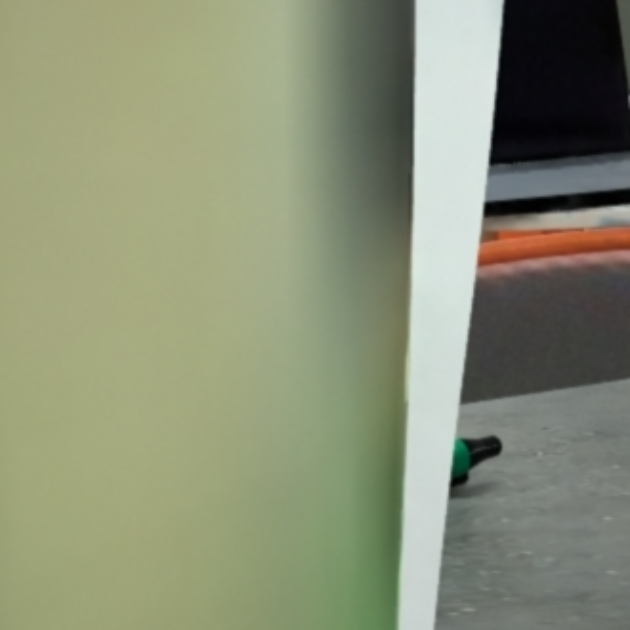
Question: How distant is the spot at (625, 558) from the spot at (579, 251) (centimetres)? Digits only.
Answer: 142.4

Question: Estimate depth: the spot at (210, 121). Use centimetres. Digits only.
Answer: 45.1

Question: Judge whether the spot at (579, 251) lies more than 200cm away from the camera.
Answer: yes

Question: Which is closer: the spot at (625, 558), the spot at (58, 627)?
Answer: spot at (58, 627)

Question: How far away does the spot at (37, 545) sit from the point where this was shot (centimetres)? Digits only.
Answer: 44.6

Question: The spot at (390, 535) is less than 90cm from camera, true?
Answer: yes

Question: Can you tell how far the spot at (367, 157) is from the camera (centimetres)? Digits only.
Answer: 46.7

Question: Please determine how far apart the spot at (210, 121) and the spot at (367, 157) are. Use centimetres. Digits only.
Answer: 2.5

